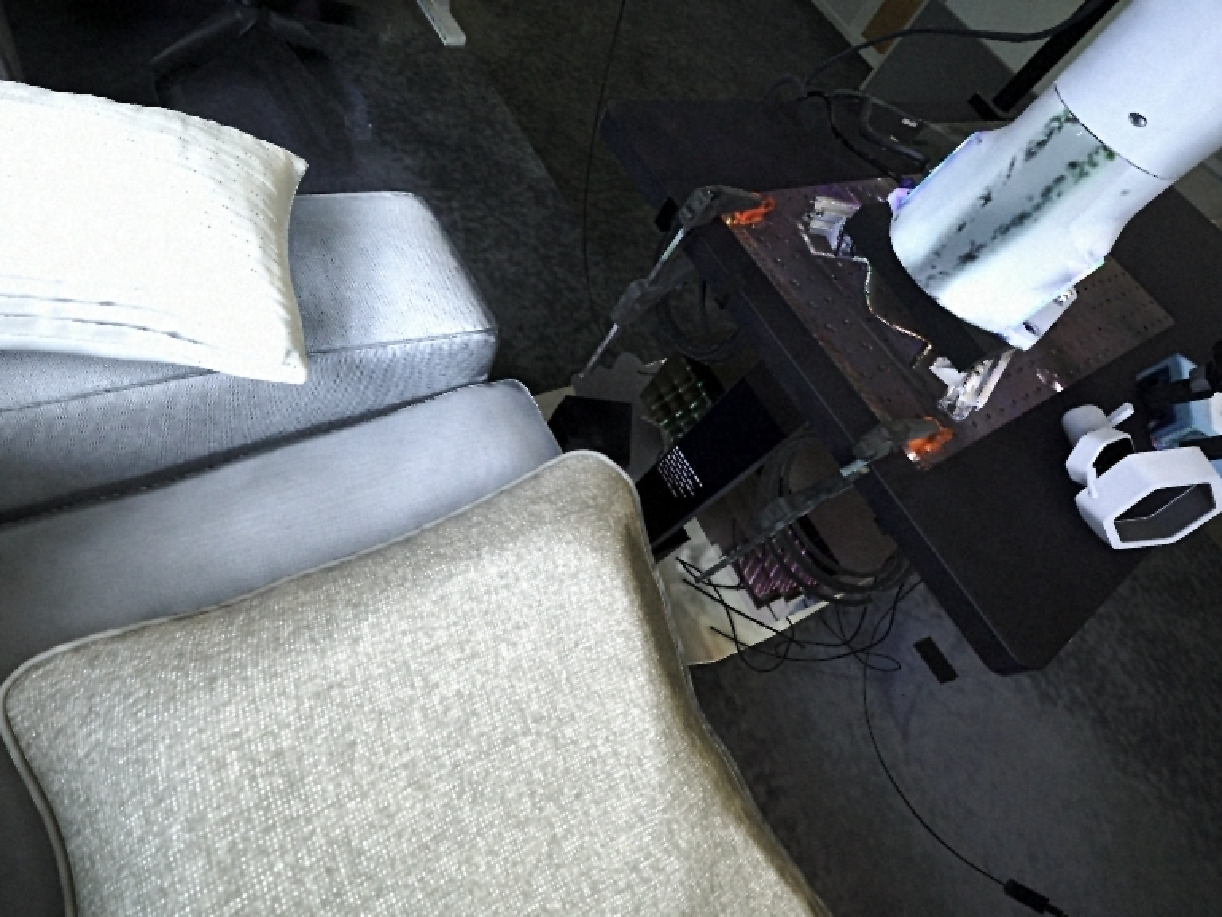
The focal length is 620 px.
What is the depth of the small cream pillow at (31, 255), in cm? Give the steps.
Actual span ~ 22.3 cm
Opposite edges: (24, 350), (46, 89)
Span in the image = sqrt((46 - 24)**2 + (350 - 89)**2) = 262 px
Distance = focal length * actual span / span in the image = 620 * 22.3 / 262 = 52.8 cm
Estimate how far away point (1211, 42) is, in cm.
35.8
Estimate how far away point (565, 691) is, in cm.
46.0
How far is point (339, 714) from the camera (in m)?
0.403
